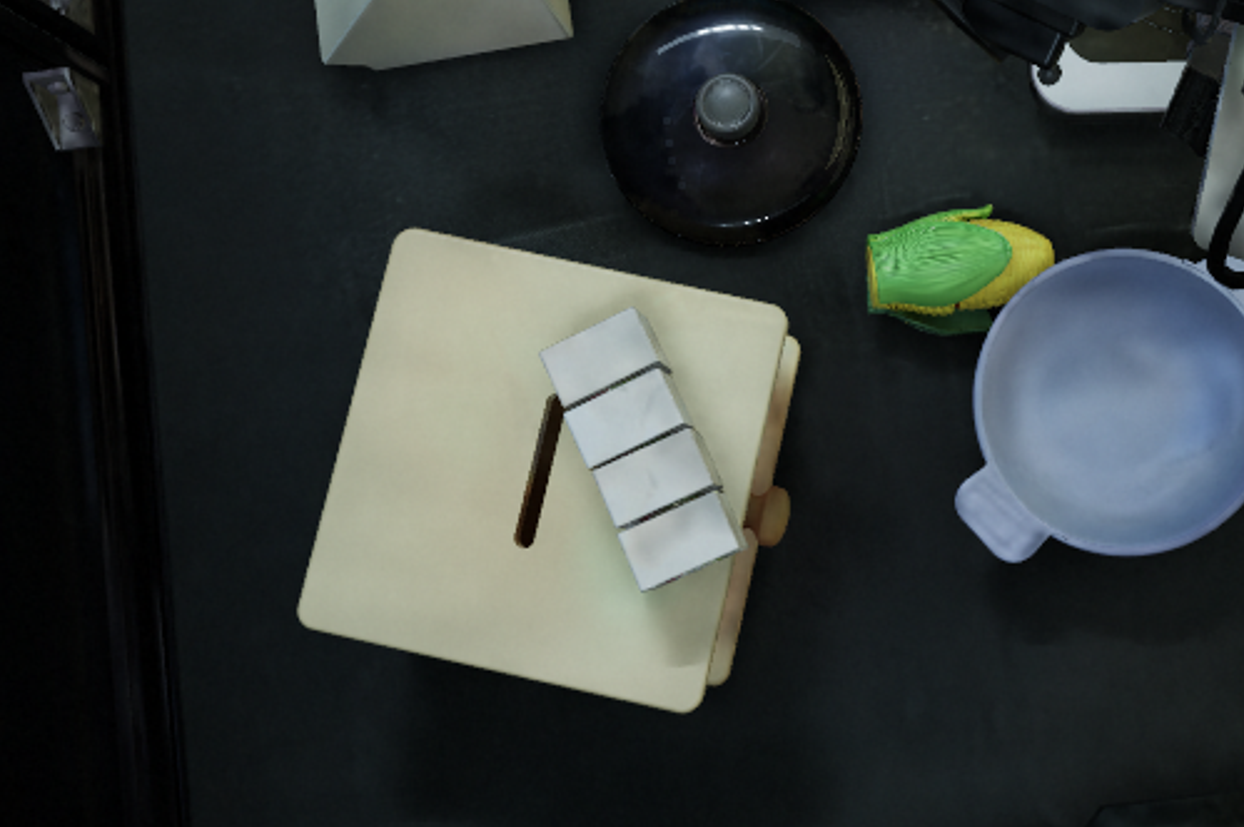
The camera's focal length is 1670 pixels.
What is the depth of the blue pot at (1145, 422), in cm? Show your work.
Physical size: about 12.2 cm
Edges: (1102, 555), (1150, 251)
Apparent size = sqrt((1150 - 1102)^2 + (555 - 251)^2) = 308 px
Depth = focal length * physical size / apparent size = 1670 * 12.2 / 308 = 66.1 cm
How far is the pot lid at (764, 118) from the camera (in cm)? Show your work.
Physical size: about 11.5 cm
Edges: (598, 118), (862, 118)
Apparent size = 862 - 598 = 264 px
Depth = focal length * physical size / apparent size = 1670 * 11.5 / 264 = 72.7 cm
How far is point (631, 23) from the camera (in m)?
0.743
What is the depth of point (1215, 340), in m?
0.691
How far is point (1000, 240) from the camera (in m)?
0.678
